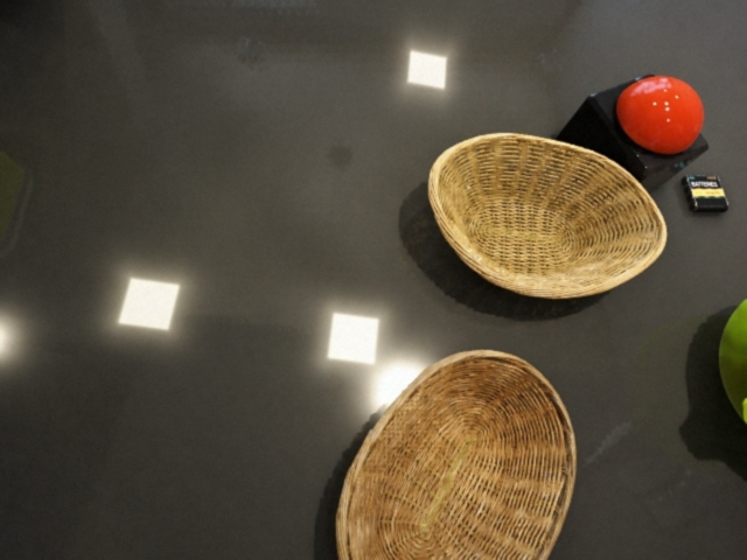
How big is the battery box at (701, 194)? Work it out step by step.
Actual size ≈ 4.4 cm
Opposite edges: (685, 194), (723, 194)
Apparent size = 723 - 685 = 38 px
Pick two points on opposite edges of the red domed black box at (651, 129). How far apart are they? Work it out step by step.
Actual size ≈ 12.8 cm
Opposite edges: (591, 95), (699, 156)
Apparent size = sqrt((699 - 591)^2 + (156 - 95)^2) = 124 px
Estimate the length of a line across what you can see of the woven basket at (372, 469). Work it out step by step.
Actual size ≈ 18.0 cm
Opposite edges: (356, 455), (576, 455)
Apparent size = 576 - 356 = 220 px
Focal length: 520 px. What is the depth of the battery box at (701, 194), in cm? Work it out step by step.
Depth = focal length * actual size / apparent size = 520 * 4.4 / 38 = 60.2 cm
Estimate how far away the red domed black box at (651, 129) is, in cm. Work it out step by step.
Depth = focal length * actual size / apparent size = 520 * 12.8 / 124 = 53.7 cm
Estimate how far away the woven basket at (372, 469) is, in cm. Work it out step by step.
Depth = focal length * actual size / apparent size = 520 * 18.0 / 220 = 42.5 cm
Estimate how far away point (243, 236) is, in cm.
50.9
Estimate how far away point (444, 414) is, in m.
0.47
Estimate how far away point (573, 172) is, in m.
0.55
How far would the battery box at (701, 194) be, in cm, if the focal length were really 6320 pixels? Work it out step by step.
Depth = focal length * actual size / apparent size = 6320 * 4.4 / 38 = 731.8 cm
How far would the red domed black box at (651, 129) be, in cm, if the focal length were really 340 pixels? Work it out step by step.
Depth = focal length * actual size / apparent size = 340 * 12.8 / 124 = 35.1 cm
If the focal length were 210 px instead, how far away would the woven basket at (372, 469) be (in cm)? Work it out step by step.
Depth = focal length * actual size / apparent size = 210 * 18.0 / 220 = 17.2 cm
